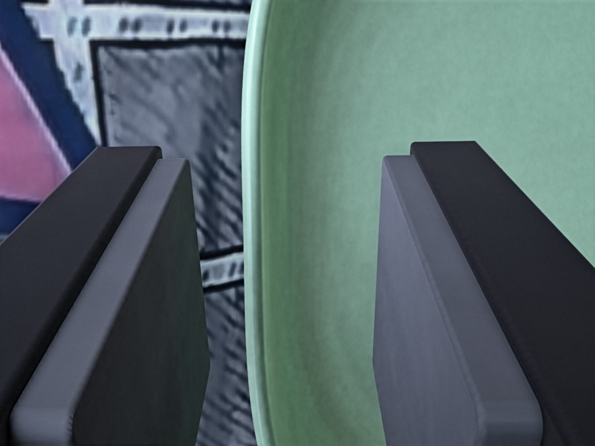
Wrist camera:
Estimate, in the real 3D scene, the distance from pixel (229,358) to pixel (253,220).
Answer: 40 mm.
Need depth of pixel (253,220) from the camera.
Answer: 84 mm.
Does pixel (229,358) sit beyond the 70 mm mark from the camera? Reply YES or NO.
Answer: YES.
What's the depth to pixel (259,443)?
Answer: 88 mm.
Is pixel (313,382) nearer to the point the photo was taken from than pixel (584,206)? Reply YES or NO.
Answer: YES.
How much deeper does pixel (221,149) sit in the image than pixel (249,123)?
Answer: 27 mm.
